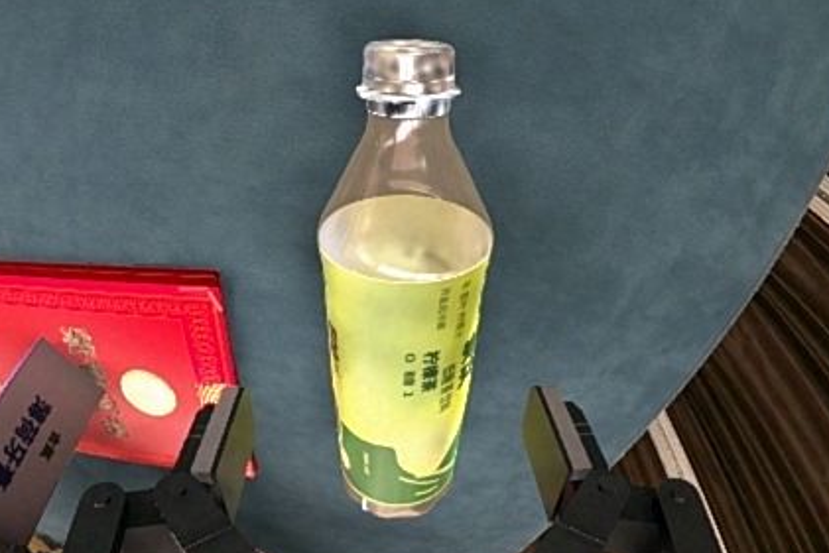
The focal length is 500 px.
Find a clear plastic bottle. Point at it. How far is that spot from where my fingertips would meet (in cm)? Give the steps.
Where the fingertips would meet: pixel (389, 399), depth ≈ 15.3 cm
Clear plastic bottle: pixel (406, 404), depth ≈ 18.2 cm
Forward = object depth − fingertip depth = 18.2 − 15.3 = 2.9 cm
Right of the fingertips ≈ 0.7 cm
Down from the fingertips ≈ 1.0 cm
Total distance = √(forward² + right² + down²) = √(2.9² + 0.7² + 1.0²) = 3.1 cm
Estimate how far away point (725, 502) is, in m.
0.654
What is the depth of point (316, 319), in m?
0.238
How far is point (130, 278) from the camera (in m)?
0.219
